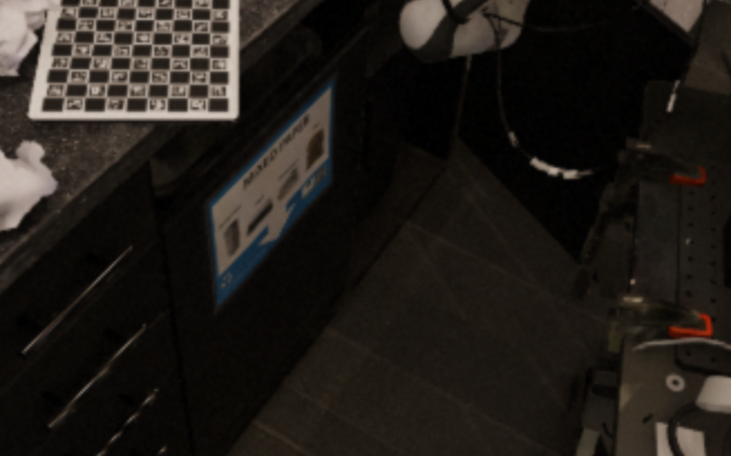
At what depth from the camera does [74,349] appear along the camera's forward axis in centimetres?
109.0

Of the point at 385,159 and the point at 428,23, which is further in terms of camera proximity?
the point at 385,159

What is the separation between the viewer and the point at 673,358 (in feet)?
3.257

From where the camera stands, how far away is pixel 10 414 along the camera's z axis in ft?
3.402

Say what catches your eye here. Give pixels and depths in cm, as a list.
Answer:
- bin door [233,314]: 143.3 cm

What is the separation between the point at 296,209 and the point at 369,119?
171mm

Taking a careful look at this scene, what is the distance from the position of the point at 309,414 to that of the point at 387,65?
627 mm

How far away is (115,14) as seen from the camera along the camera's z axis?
108.0 cm

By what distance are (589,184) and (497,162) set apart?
27.7 centimetres

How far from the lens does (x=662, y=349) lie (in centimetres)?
99.9

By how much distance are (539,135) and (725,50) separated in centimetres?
93.0

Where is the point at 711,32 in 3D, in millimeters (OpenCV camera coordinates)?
(907, -511, 2528)

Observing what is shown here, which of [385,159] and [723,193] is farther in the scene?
[385,159]

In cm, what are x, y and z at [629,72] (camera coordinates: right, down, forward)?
(42.2, -24.8, 155.3)

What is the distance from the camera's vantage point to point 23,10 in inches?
39.21

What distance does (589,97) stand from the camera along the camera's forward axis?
1.664 meters

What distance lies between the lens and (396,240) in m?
2.025
